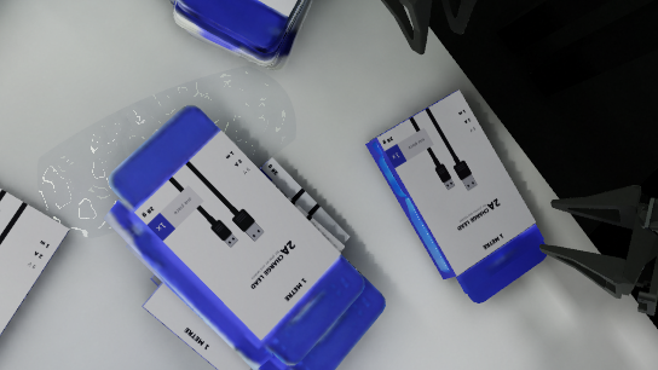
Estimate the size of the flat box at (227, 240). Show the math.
Physical size ~ 22.4 cm
Endpoints: (137, 148), (322, 337)
Size in pixels = sqrt((322 - 137)**2 + (337 - 148)**2) = 264 px
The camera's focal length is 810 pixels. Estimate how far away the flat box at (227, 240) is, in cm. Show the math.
Distance from the camera = focal length * physical size / size in pixels = 810 * 22.4 / 264 = 68.7 cm
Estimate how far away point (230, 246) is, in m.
0.687
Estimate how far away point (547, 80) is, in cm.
139.3
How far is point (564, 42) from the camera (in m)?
1.459
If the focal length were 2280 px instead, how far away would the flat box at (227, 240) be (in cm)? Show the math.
Distance from the camera = focal length * physical size / size in pixels = 2280 * 22.4 / 264 = 193.5 cm
